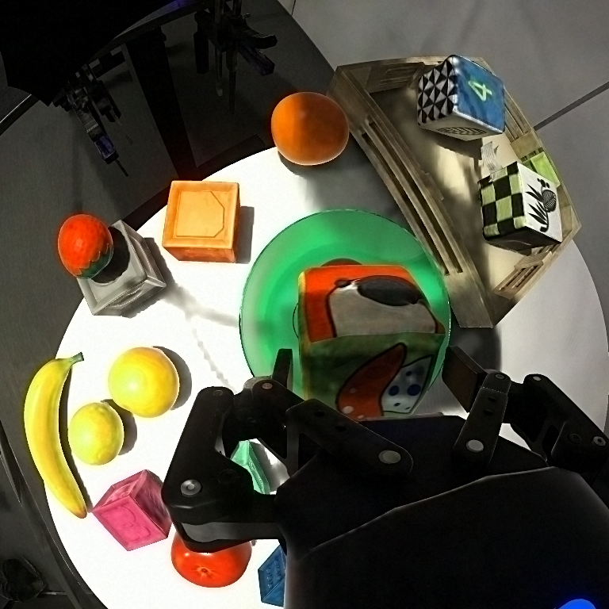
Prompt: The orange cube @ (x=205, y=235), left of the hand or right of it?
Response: left

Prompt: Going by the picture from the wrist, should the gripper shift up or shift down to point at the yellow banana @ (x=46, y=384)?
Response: down

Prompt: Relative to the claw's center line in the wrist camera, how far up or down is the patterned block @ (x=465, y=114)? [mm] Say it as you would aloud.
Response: one hundred ninety-nine millimetres up

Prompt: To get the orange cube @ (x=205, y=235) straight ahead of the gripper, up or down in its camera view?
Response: up

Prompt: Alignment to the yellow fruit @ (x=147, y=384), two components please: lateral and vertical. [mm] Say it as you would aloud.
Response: one hundred fifty-two millimetres to the left / thirty-five millimetres down

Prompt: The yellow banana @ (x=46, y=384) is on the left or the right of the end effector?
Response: left

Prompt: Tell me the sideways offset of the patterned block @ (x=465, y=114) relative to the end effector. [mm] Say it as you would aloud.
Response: one hundred twenty-six millimetres to the right

